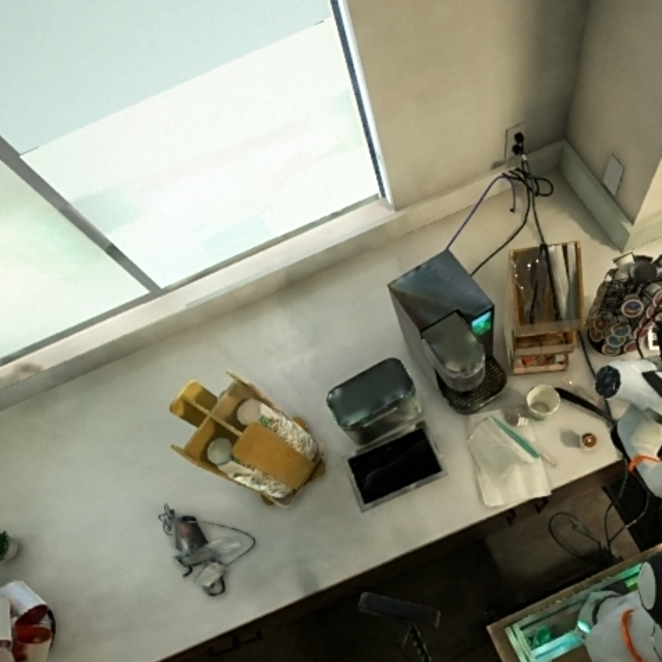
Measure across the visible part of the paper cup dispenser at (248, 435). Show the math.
Physical size ~ 22.1 cm
Endpoints: (220, 476), (273, 402)
Size in pixels = sqrt((273 - 220)**2 + (476 - 402)**2) = 91 px
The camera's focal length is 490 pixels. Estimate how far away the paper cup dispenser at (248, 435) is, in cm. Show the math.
Depth = focal length * physical size / size in pixels = 490 * 22.1 / 91 = 119.0 cm
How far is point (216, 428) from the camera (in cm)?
118.1
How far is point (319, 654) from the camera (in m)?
2.145
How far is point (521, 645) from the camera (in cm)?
134.5
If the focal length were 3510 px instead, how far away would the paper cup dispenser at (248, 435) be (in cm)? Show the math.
Depth = focal length * physical size / size in pixels = 3510 * 22.1 / 91 = 852.4 cm
